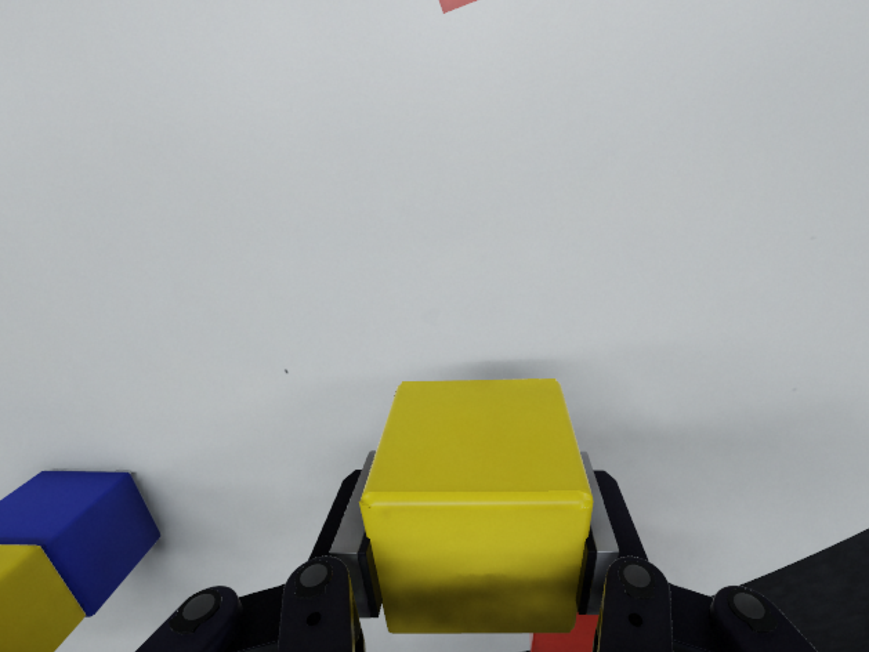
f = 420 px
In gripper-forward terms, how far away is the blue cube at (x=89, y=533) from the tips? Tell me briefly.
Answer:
42 mm from the fingertips.
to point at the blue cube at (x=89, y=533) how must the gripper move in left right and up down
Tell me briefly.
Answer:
About 190 mm left and 77 mm down.
